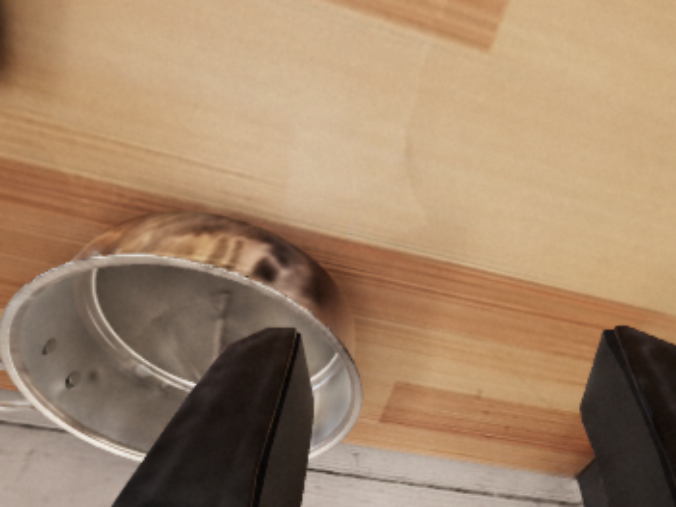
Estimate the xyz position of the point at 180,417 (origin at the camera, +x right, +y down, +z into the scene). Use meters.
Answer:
(-0.021, 0.023, 0.069)

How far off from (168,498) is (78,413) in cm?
12.4

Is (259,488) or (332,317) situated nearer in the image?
(259,488)

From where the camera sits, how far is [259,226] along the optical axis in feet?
0.455

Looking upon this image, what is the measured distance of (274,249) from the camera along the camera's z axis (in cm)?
13.3

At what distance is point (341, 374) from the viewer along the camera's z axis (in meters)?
0.168

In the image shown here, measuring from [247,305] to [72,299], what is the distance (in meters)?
0.052

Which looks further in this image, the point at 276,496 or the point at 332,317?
the point at 332,317

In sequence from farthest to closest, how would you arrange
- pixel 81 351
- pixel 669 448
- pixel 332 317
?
1. pixel 81 351
2. pixel 332 317
3. pixel 669 448

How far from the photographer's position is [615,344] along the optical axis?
0.231 ft

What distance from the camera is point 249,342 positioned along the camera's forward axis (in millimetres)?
80

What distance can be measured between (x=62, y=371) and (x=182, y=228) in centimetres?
6.9

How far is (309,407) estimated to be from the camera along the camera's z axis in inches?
3.39

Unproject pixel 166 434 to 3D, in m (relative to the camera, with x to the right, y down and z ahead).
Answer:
(-0.022, 0.024, 0.067)

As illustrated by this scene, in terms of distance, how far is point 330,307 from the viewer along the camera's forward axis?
0.444ft

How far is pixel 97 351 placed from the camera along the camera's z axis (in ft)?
0.574

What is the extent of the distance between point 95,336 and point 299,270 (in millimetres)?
85
